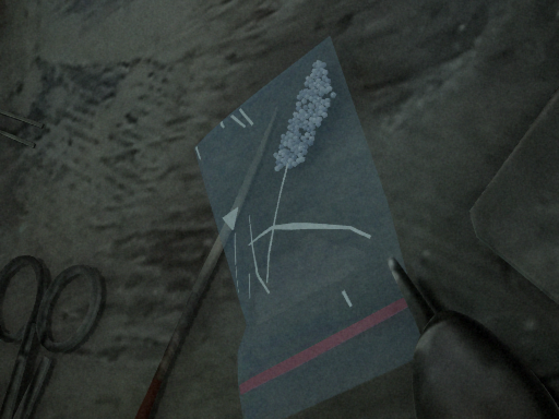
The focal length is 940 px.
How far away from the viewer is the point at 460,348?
206 mm

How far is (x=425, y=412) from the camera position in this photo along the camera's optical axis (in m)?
0.204

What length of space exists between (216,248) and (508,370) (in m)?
0.116

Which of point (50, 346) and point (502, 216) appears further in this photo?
point (50, 346)

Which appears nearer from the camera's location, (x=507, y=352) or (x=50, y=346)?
(x=507, y=352)

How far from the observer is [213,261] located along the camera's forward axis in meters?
0.291

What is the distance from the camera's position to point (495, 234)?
0.218 meters

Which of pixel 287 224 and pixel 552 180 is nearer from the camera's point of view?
pixel 552 180

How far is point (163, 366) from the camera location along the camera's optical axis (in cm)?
29.0

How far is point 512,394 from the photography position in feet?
0.641

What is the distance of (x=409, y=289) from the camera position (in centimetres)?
23.3

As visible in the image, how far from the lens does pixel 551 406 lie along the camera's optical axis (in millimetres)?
198

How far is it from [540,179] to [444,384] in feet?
0.173

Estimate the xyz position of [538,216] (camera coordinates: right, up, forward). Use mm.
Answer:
(59, -2, 213)

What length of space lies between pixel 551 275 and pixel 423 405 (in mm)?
40

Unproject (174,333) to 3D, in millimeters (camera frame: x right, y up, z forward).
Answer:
(-33, -38, 290)

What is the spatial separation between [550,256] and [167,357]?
0.130 meters

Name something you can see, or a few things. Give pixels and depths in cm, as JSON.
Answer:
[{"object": "thin rod", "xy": [203, 277], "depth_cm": 29.0}, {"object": "scissors", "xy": [37, 321], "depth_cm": 33.2}]
